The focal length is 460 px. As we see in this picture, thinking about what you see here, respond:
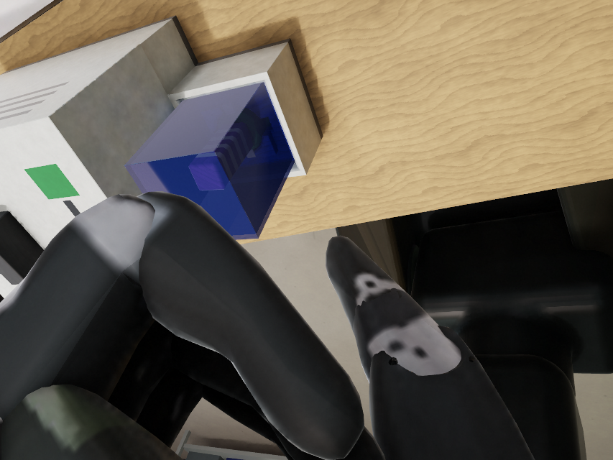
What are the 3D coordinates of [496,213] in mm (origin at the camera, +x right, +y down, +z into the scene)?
(285, -24, 711)

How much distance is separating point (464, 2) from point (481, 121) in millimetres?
72

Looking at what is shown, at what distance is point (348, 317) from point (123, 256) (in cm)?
8.4

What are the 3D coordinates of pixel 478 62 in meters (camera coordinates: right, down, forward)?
(0.097, -0.095, 0.268)

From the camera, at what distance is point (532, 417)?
44.6cm

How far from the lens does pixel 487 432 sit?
0.320 ft

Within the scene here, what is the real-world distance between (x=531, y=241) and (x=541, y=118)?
0.366 m

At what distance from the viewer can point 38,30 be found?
326 millimetres

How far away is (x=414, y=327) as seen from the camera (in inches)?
4.59

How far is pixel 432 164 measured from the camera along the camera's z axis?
321 mm

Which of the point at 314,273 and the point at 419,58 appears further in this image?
the point at 314,273

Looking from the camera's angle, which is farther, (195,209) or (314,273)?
(314,273)

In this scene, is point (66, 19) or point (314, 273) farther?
point (314, 273)

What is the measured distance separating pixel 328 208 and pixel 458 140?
0.372ft

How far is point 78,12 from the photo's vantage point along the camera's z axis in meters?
0.308

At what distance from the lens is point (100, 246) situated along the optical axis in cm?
5.7

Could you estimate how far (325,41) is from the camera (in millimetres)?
280
